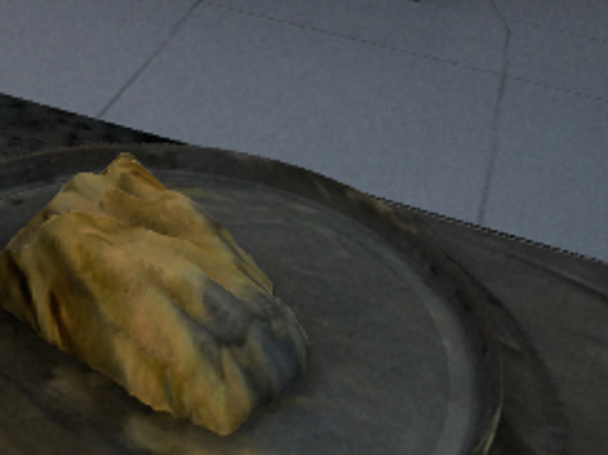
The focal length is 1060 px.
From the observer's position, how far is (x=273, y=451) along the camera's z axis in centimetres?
47.3

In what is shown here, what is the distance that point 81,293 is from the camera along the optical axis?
506mm

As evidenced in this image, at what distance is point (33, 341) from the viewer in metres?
0.518

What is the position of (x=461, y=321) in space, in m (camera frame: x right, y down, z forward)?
(0.083, 0.050, 0.561)

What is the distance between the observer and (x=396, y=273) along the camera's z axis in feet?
1.952

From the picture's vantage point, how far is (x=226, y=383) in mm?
476

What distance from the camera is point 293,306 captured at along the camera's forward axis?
0.561 metres

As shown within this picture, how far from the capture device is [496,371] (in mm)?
514

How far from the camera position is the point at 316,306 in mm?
563

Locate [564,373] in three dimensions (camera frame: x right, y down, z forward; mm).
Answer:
(132, 74, 542)

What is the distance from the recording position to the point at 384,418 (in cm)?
49.7

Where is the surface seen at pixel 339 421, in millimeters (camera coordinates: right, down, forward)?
(16, 90, 493)
